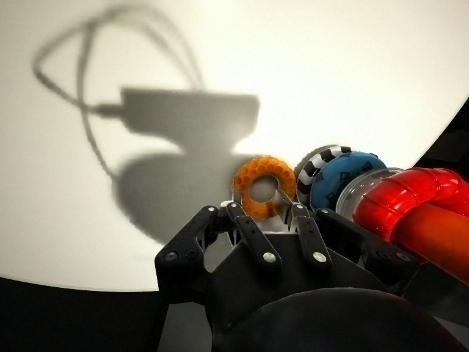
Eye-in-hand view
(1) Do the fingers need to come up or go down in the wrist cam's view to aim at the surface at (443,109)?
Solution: up
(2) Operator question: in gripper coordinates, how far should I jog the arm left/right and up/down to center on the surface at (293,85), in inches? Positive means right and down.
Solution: +1.8, -4.8
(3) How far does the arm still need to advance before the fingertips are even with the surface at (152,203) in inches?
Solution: 1.0
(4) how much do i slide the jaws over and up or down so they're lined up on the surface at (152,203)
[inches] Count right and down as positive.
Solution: -5.3, +0.8
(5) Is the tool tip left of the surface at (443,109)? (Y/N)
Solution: Y
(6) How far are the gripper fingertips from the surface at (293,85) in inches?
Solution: 5.4
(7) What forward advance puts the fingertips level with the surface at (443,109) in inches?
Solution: 2.5
